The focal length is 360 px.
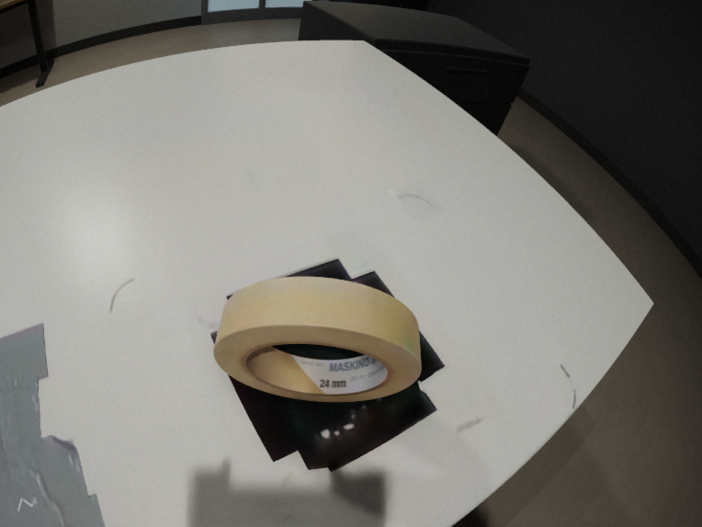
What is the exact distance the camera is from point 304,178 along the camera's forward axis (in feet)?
1.189

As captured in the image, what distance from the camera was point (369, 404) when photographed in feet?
0.762

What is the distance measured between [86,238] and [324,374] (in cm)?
24.8

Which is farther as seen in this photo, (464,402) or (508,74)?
(508,74)

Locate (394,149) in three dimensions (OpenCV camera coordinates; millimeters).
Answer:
(55, -142, 430)

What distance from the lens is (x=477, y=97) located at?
1238 mm

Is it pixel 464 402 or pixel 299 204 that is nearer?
pixel 464 402

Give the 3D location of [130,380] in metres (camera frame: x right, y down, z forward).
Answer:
(-0.152, 0.081, 0.206)

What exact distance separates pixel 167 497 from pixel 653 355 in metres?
1.982

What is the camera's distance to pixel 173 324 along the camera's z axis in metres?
0.239

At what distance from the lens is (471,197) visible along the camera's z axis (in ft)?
1.312

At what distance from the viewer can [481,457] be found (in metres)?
0.218

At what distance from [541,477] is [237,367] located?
1160mm

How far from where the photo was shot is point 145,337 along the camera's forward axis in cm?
22.7

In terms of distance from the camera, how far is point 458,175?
0.423 meters

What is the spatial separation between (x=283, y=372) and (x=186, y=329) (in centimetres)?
8.5

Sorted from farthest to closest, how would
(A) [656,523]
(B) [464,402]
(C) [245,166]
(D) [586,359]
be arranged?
(A) [656,523], (C) [245,166], (D) [586,359], (B) [464,402]

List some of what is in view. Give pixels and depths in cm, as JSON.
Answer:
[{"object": "beige tape", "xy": [376, 316], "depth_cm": 15.2}]
